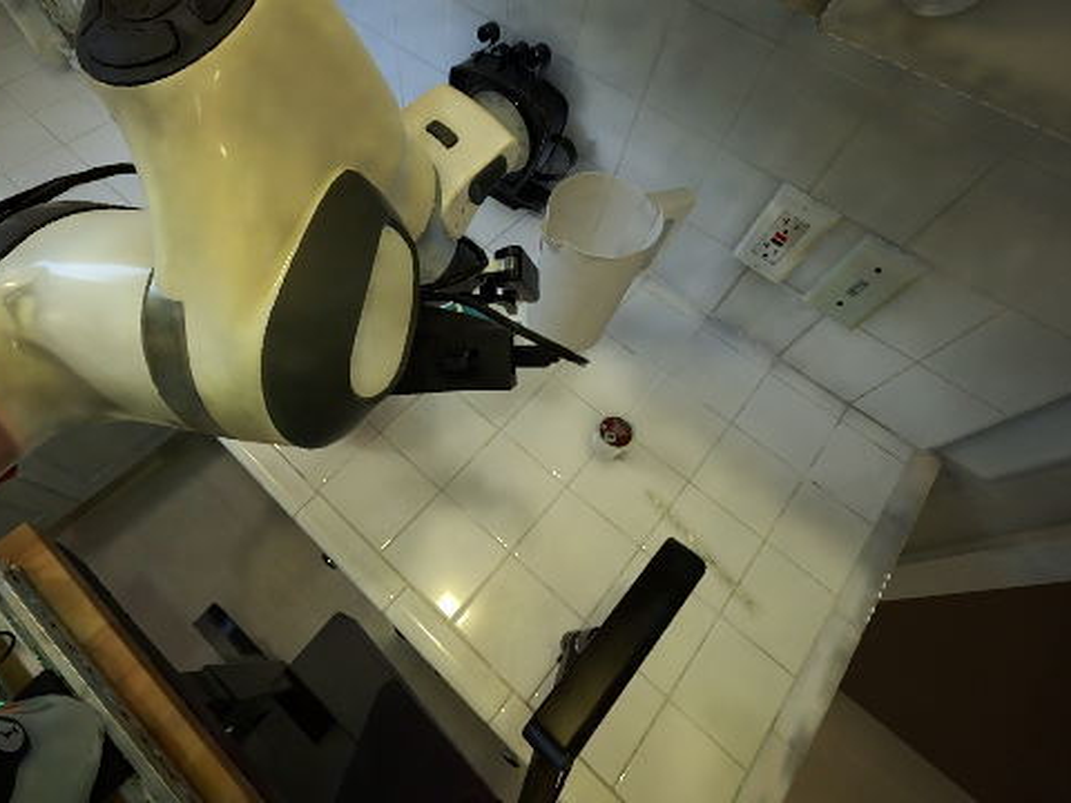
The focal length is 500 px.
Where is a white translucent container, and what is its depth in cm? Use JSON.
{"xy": [592, 228], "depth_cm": 65.4}
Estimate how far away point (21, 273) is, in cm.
19.0
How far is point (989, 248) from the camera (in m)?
0.479
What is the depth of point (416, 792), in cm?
95.3
